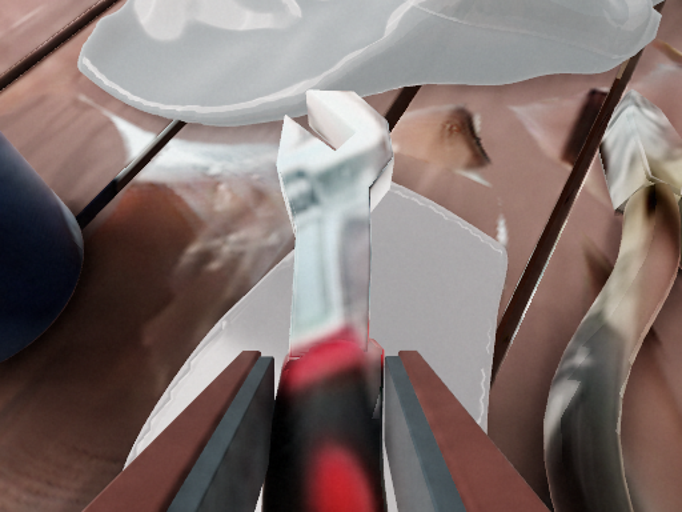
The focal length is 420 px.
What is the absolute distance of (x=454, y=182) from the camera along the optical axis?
151mm

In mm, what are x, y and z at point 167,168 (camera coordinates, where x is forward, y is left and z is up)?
(154, 64, 32)

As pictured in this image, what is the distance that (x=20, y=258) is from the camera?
105mm

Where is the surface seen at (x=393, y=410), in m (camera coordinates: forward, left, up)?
(0.075, -0.009, -0.027)

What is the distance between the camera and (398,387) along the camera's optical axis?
0.072m

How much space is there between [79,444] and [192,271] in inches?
2.20

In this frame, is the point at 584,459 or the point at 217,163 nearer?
the point at 584,459

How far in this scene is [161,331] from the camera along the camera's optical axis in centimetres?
12.7

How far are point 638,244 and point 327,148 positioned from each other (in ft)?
0.307

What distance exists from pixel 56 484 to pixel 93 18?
196 mm

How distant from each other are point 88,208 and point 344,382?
11.7cm

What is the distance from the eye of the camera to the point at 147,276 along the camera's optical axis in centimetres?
13.5

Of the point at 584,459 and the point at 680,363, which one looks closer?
the point at 584,459

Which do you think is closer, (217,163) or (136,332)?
(136,332)

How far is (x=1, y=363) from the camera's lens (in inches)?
4.85

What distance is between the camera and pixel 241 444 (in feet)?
0.197

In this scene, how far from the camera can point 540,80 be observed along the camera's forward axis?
173mm

